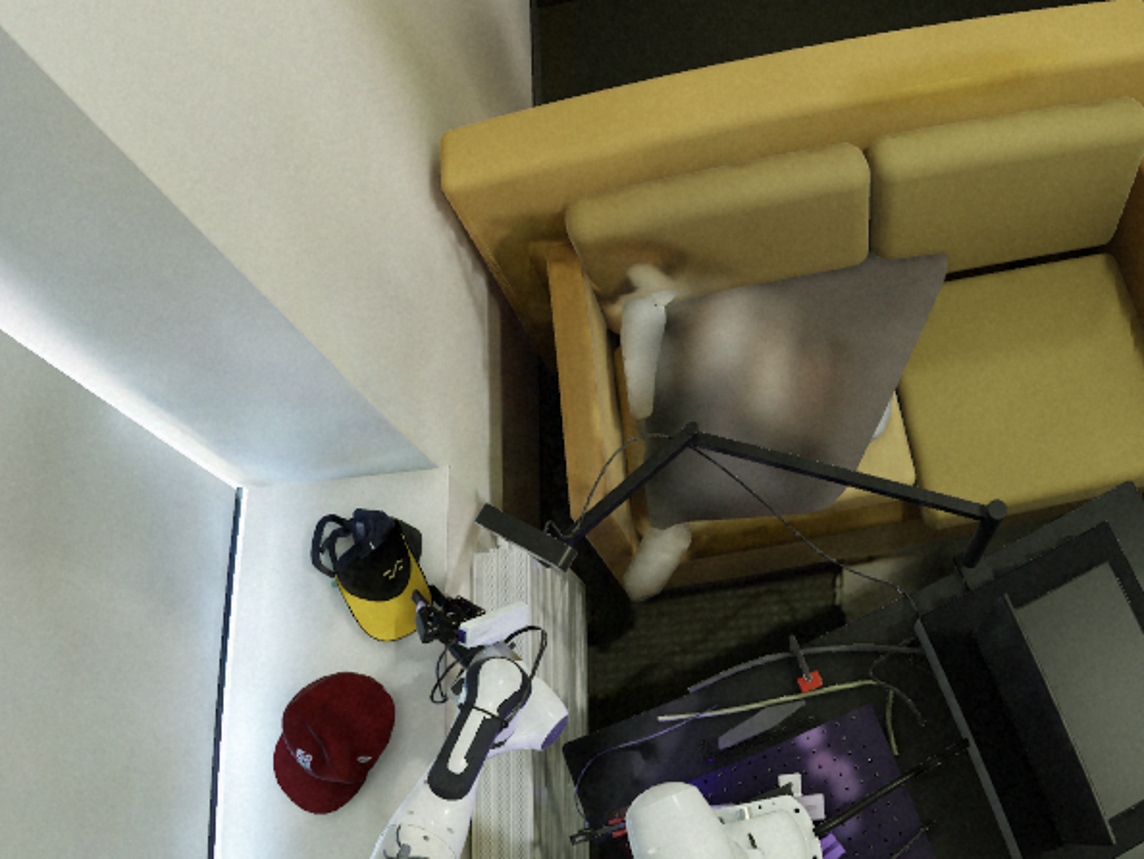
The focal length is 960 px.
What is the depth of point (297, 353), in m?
1.373
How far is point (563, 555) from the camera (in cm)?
124.0
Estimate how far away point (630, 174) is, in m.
1.813
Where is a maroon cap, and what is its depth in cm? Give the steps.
Position in the image: (305, 763)
Edges: (283, 710), (373, 765)
Apparent size = sqrt((373 - 283)^2 + (765 - 710)^2) = 105 px
True size ≈ 18.1 cm
Depth = focal length * true size / apparent size = 960 * 18.1 / 105 = 165.5 cm
